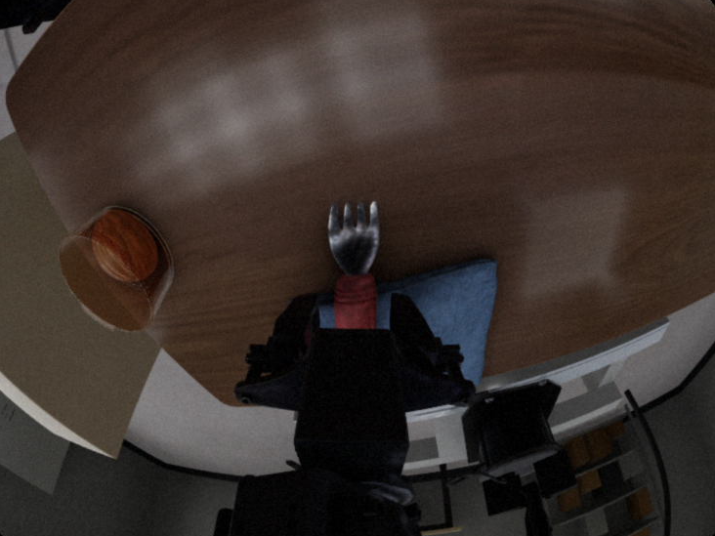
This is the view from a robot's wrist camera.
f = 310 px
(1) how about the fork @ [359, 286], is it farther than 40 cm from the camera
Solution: No.
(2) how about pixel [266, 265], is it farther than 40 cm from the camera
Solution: No.
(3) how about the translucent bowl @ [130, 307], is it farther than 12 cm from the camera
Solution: Yes.
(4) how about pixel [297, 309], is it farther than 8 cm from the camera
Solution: Yes.
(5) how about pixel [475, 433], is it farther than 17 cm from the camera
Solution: Yes.
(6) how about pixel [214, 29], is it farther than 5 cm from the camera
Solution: Yes.
